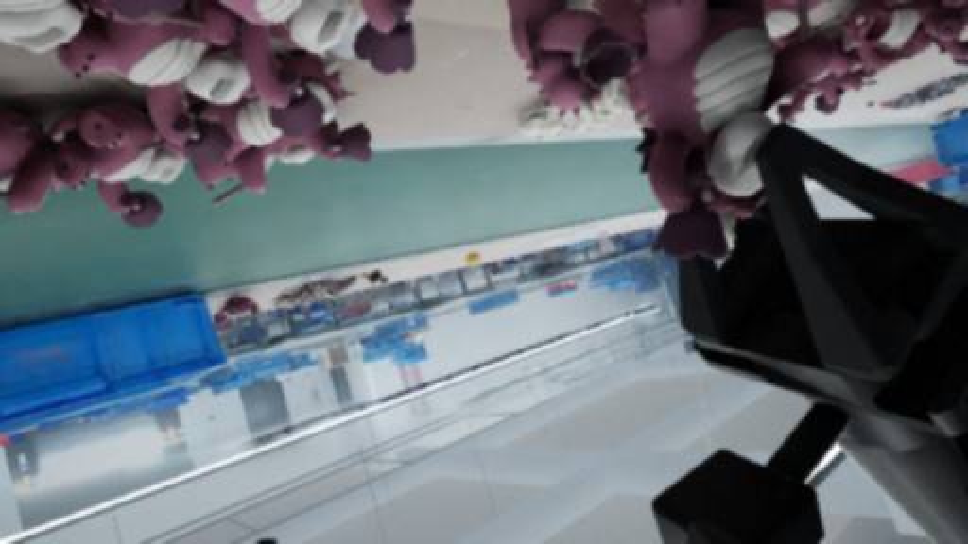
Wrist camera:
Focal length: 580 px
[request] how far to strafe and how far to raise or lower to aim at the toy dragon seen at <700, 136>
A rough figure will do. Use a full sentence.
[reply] Pointing the fingers straight at the toy dragon seen at <700, 136> calls for a shift of 3 inches to the right and 3 inches up.
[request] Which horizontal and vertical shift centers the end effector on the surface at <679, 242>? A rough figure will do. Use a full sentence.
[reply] To line the gripper up with the surface at <679, 242>, it should move 2 inches to the right and 2 inches up.
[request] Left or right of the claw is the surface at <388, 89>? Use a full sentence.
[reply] To line up with the surface at <388, 89>, the gripper must shift left.
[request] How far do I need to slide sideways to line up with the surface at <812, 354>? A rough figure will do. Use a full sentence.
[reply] The lateral move that lines the hand up with the surface at <812, 354> is 5 inches to the right.
